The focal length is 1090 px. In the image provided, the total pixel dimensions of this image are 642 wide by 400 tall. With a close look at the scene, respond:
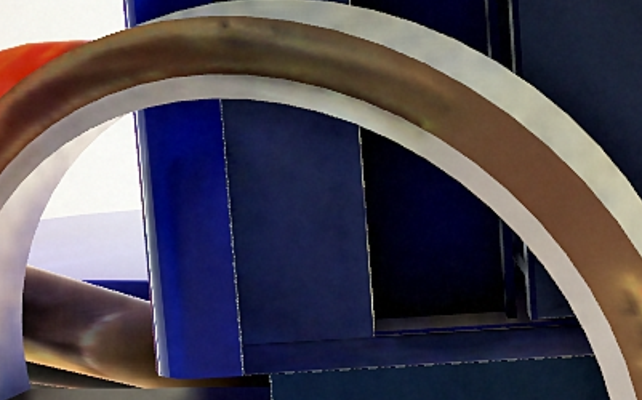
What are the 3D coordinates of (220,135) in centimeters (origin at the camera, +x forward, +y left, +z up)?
(12.0, 1.1, 0.7)

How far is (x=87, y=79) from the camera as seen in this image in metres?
0.107

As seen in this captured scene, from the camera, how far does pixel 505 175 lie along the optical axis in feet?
0.315

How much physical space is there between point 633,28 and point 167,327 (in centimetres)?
6.0

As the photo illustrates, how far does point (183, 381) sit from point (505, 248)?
0.054 meters

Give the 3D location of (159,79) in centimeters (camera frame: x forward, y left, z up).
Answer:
(10.5, 1.6, 1.2)

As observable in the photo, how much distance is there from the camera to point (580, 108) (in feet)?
0.370

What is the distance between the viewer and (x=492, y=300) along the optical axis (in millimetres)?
126

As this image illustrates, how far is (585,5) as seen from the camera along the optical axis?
4.39 inches

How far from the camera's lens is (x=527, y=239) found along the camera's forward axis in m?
0.097

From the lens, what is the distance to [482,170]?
0.097 metres

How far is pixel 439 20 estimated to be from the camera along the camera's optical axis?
123mm

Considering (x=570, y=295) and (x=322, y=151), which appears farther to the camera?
(x=322, y=151)

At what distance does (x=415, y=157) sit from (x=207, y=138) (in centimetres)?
2.4

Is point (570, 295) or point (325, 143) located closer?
point (570, 295)

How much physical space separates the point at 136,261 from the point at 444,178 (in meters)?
0.086

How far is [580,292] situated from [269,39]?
0.119ft

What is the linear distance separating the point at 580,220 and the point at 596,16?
27mm

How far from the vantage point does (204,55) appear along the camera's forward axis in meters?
0.102

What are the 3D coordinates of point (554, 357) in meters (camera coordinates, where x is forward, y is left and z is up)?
(0.119, -0.026, -0.017)
